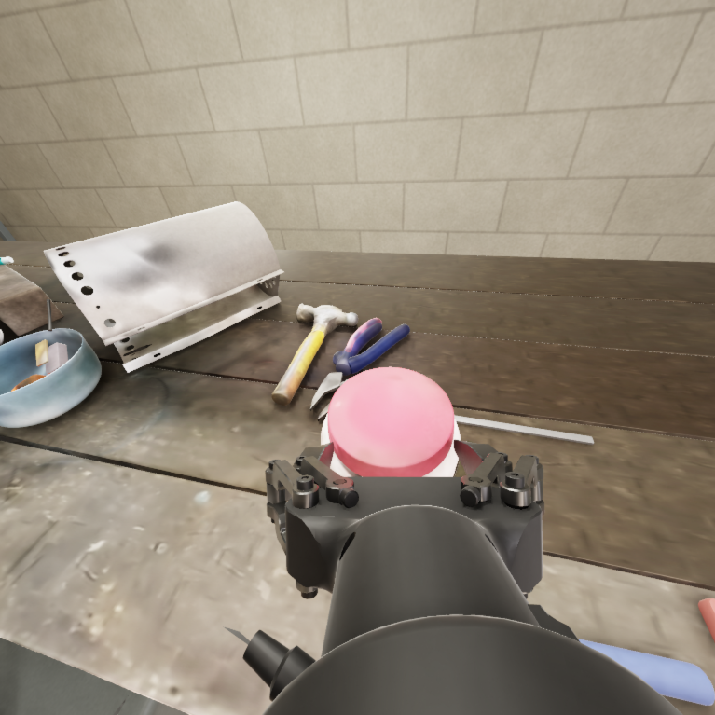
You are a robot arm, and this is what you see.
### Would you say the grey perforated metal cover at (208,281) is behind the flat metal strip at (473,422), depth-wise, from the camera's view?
Yes

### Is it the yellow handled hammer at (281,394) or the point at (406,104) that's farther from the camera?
The point at (406,104)

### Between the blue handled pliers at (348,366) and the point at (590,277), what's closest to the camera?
The blue handled pliers at (348,366)

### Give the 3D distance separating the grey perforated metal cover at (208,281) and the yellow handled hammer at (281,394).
Approximately 217 mm

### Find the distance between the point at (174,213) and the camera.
Approximately 1590 mm

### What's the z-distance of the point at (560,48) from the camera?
Approximately 934 mm

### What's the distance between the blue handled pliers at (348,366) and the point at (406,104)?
Approximately 1156 mm

